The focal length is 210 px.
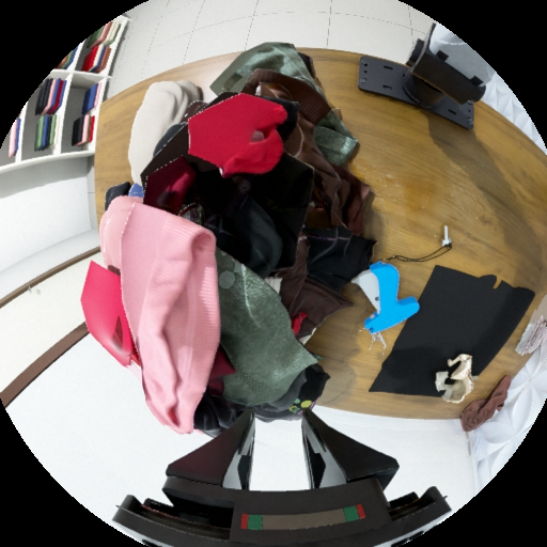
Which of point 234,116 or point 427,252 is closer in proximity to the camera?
point 234,116

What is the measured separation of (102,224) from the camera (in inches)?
10.33

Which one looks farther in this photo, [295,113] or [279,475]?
[279,475]

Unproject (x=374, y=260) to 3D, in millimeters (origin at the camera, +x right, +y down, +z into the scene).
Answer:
(165, -22, 312)

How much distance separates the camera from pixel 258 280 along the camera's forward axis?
149 mm

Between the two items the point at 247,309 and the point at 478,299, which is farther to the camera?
the point at 478,299

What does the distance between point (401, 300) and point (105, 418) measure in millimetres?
815

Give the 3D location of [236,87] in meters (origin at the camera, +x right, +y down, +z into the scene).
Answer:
(-0.048, -0.243, 0.190)

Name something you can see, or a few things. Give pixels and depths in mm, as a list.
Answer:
- pink garment (175,252): 137 mm
- crimson garment (220,136): 115 mm
- cream printed cloth (457,389): 299 mm

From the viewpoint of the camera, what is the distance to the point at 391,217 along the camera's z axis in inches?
10.86

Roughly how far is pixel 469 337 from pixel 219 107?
0.565 m

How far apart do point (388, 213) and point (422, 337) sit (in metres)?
0.260

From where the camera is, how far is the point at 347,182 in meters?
0.256

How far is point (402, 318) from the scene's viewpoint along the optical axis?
310mm

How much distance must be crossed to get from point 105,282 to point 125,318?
0.074 meters

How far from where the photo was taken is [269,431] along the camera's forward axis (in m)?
0.465

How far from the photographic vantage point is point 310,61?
0.657ft

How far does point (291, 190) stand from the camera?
0.168m
